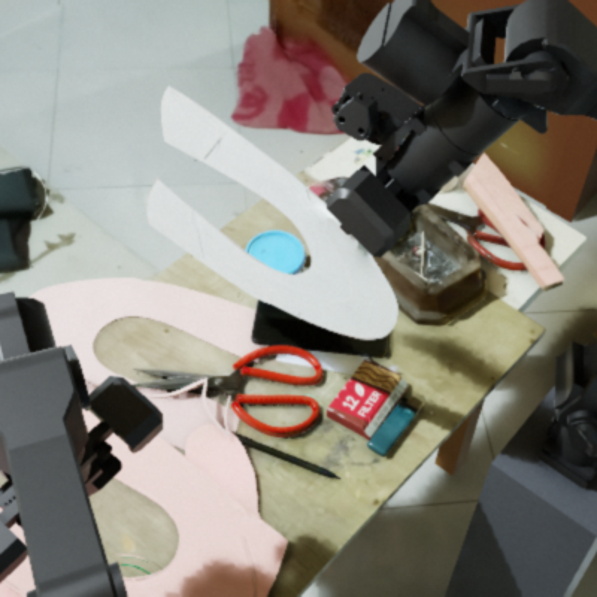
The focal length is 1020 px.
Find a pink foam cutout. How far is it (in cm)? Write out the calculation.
Location: (224, 454)
Endpoints: (217, 483), (246, 451)
Apparent span = √((246 - 217)² + (483 - 451)²) = 43 px
True span ≈ 4.6 cm
Distance from the camera = focal length × true span / apparent span = 1020 × 4.6 / 43 = 109.1 cm
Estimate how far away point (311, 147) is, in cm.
232.7
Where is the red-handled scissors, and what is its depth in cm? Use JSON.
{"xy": [463, 223], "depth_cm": 137.3}
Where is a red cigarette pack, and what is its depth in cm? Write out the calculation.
Location: (378, 390)
Endpoints: (346, 383), (389, 414)
Apparent span = √((389 - 346)² + (414 - 383)²) = 53 px
True span ≈ 6.1 cm
Distance from the camera = focal length × true span / apparent span = 1020 × 6.1 / 53 = 117.4 cm
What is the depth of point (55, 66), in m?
2.384
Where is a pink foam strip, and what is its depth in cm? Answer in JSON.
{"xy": [509, 224], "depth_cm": 136.3}
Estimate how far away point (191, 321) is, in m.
1.215
